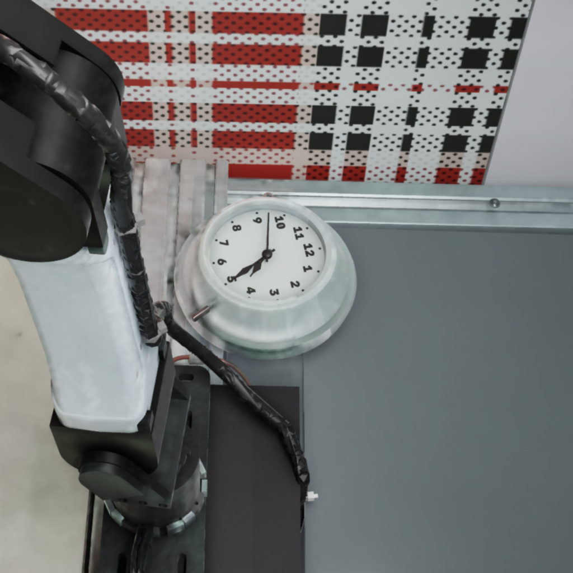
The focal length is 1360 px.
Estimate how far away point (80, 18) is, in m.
1.008
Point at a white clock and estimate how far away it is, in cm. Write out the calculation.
Position in the image: (260, 273)
Edge pixels: (204, 219), (325, 340)
Size in the image = √((325 − 204)² + (340 − 219)²) = 171 px
True size ≈ 13.1 cm
Depth = focal length × true size ÷ size in the image = 1360 × 13.1 ÷ 171 = 104.2 cm
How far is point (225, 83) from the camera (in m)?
1.070
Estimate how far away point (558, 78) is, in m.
1.064
